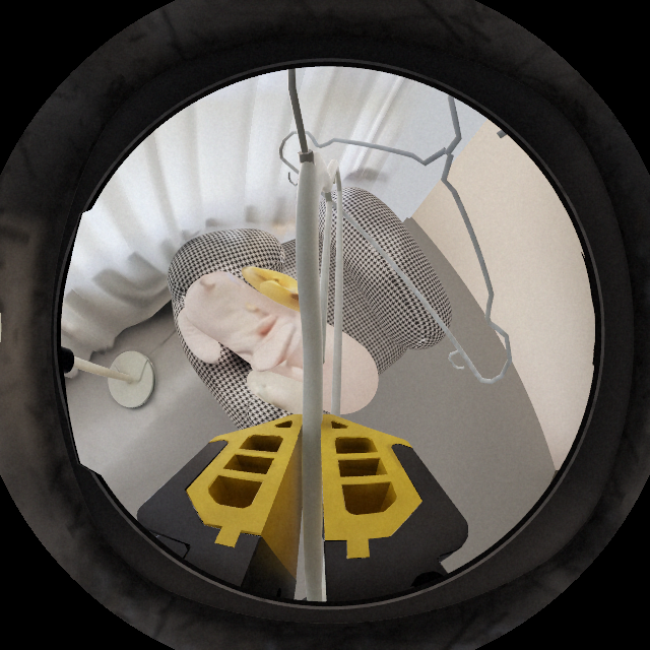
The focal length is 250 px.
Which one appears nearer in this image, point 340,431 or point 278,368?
point 340,431

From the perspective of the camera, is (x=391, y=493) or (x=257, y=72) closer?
(x=257, y=72)

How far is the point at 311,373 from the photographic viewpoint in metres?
0.078

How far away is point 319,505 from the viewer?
0.230 ft

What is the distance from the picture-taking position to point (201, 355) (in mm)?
734

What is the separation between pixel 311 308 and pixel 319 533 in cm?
8.1

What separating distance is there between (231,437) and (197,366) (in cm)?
84.2

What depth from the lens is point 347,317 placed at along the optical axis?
3.404ft

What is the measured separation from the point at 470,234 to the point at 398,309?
734mm

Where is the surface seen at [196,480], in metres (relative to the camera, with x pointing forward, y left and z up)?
(0.042, 0.029, -0.035)

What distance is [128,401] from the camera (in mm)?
992

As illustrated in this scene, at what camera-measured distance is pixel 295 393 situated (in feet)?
2.227

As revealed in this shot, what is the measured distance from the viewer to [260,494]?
0.041m

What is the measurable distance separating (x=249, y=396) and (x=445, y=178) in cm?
78.4

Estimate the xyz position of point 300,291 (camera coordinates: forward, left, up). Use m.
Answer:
(0.074, 0.007, 0.010)

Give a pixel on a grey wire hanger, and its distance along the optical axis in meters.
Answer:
[479, 253], 0.182 meters

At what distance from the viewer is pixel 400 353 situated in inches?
43.38

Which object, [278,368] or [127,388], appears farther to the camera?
[127,388]
